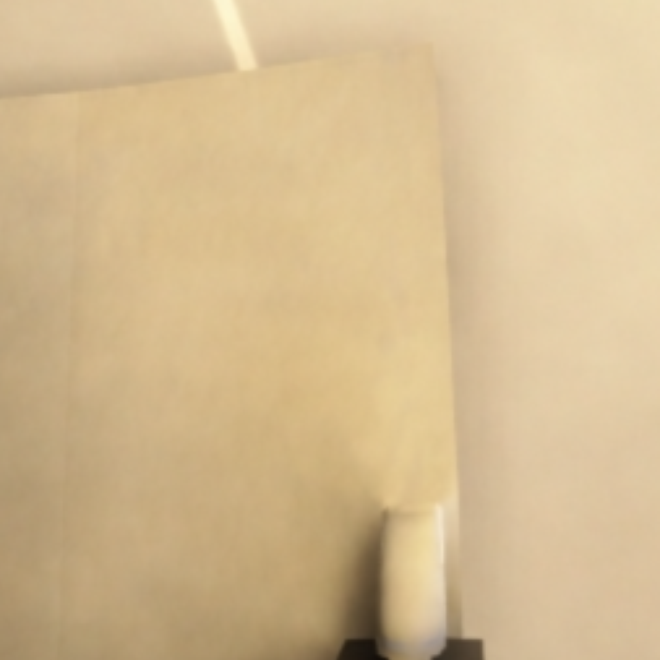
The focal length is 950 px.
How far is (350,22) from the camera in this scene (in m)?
0.18

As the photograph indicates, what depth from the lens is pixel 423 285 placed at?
14.7 cm

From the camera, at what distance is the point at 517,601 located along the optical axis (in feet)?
0.58

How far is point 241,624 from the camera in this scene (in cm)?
15.8

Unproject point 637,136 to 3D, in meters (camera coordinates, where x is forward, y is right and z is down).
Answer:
(0.174, 0.059, -0.037)

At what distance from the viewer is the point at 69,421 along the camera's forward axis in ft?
0.57

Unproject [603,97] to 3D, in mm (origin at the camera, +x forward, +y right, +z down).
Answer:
(175, 53, -45)

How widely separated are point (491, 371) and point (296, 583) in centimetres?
5.3

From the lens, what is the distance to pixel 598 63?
175mm

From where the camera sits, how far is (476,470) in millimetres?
179

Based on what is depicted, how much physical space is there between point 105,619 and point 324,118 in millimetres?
89

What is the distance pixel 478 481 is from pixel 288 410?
0.144ft

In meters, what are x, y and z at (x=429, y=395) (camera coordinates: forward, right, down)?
(0.146, 0.015, 0.010)

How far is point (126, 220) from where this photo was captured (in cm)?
17.0

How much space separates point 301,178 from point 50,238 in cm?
4.8

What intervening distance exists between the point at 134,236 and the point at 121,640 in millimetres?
66

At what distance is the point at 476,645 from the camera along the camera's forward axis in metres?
0.14

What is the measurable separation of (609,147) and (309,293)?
0.217 feet
